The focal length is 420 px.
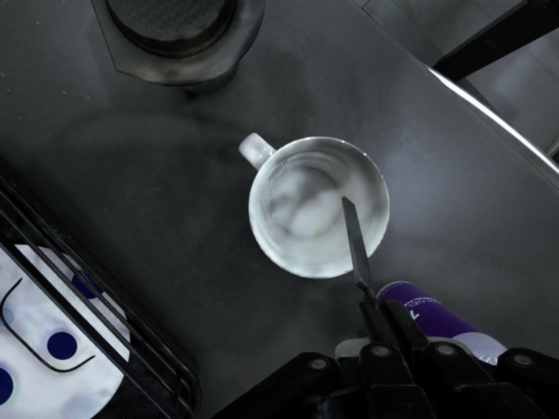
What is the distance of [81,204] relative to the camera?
14.08 inches

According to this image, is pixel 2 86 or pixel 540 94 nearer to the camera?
pixel 2 86

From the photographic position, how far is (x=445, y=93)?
36.3 cm

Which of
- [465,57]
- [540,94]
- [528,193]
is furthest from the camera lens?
[540,94]

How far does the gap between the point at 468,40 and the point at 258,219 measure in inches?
36.21

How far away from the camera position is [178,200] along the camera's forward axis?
0.36 metres

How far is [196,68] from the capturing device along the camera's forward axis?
23.9 centimetres

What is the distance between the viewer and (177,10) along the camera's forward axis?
8.63 inches

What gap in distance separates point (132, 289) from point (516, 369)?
0.32m

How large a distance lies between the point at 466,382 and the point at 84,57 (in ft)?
1.20

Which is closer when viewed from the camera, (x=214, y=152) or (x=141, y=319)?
(x=141, y=319)

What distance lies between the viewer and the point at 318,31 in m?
0.36

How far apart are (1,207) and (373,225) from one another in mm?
252

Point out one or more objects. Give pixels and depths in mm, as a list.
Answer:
- black dish rack (169, 366): 323 mm
- dark cylinder (225, 62): 239 mm
- white cup (281, 215): 353 mm

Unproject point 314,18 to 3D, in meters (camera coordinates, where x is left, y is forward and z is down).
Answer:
(-0.029, 0.355, -0.163)

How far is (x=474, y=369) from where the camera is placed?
106mm

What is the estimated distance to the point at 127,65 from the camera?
0.779 ft

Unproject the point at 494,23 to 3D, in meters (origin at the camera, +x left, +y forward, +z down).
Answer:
(-0.432, 0.839, -0.374)
